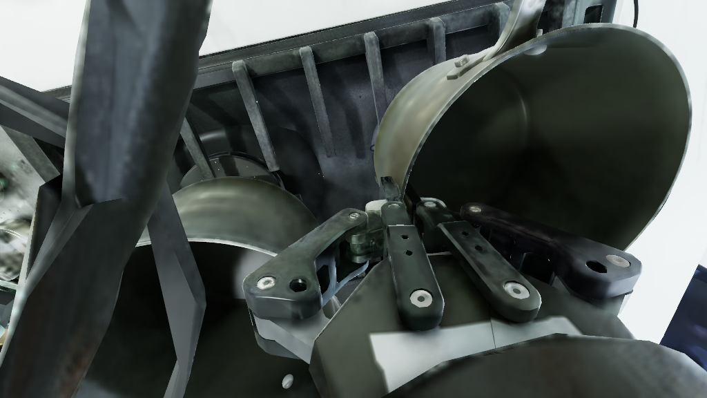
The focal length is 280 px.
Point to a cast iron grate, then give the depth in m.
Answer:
(415, 29), 0.245 m

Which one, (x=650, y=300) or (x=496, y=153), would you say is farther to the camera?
(x=650, y=300)

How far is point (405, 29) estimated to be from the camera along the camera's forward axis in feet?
0.799

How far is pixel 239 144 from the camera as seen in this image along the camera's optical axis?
0.302 meters

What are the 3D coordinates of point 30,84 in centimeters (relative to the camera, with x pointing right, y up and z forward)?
(-26.9, 9.5, 23.1)

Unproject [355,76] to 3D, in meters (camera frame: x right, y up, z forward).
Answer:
(0.002, 0.124, 0.282)

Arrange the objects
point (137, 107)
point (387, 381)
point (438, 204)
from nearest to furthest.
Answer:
point (137, 107) < point (387, 381) < point (438, 204)

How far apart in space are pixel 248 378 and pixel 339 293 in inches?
5.36

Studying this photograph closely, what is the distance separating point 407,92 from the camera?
19.4cm

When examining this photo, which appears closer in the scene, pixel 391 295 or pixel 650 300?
pixel 391 295

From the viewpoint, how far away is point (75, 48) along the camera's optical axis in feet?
0.743

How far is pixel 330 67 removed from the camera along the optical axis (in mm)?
265

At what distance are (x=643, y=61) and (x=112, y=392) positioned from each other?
15.12 inches

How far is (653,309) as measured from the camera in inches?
21.96

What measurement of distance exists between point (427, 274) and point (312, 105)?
26.2cm

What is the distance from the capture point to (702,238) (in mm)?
483

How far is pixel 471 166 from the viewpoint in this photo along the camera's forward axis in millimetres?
262

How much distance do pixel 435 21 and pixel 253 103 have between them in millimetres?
173
